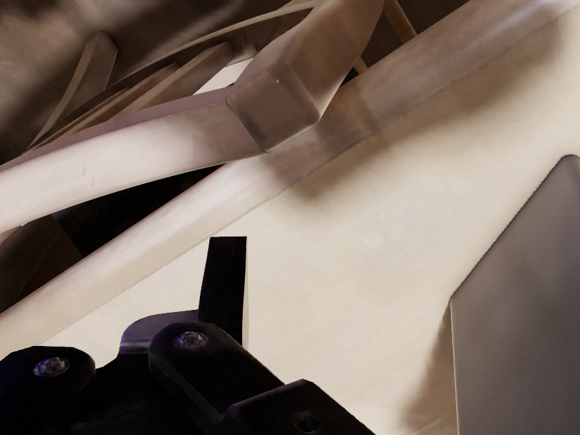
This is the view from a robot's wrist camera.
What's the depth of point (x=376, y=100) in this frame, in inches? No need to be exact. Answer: Roughly 17 inches.
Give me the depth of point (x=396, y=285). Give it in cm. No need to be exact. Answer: It's 49 centimeters away.
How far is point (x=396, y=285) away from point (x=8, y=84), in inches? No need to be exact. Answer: roughly 39 inches
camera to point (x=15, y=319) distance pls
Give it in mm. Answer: It's roughly 539 millimeters from the lens.
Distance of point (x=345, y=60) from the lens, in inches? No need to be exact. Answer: It's about 17 inches away.
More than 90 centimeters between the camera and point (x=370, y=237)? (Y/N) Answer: N
